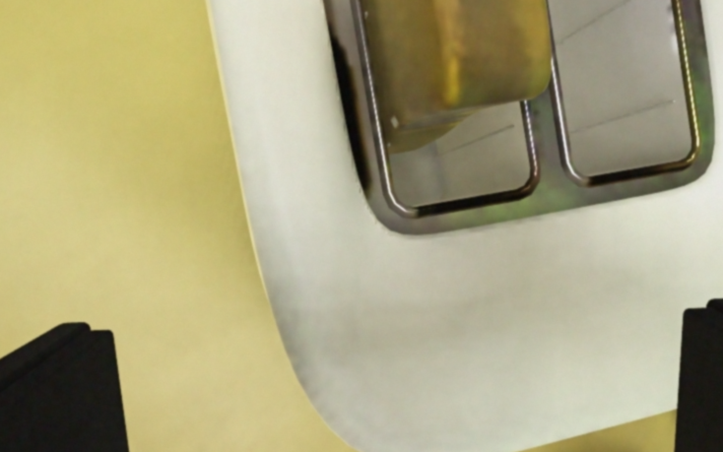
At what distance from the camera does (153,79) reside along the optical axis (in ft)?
0.893

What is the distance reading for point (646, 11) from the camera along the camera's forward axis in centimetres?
14.4

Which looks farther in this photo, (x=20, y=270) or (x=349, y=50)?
(x=20, y=270)

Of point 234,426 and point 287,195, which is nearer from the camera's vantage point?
point 287,195

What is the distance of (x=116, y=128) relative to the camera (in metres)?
0.269

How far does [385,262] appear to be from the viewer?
0.395 feet

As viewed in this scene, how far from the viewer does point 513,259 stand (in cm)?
12.6

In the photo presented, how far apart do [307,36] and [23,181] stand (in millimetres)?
200

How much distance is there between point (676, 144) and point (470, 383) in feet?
0.252

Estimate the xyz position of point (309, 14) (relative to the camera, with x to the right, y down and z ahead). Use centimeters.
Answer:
(-1.0, -4.2, 11.8)

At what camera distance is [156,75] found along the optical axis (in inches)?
10.73

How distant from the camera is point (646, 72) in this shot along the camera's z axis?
0.148 m

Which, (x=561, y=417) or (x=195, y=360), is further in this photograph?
(x=195, y=360)

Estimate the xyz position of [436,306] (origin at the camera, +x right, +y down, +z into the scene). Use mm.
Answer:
(16, 17, 122)

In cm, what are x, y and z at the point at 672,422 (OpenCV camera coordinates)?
(17.1, 10.8, 32.0)

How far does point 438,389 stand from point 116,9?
0.234 meters

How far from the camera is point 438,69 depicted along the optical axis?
0.304 ft

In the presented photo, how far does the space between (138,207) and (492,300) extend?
196mm

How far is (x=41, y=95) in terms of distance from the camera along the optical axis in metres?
0.264

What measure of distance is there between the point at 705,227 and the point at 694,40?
0.044 meters

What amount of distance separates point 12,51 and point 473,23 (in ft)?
0.806
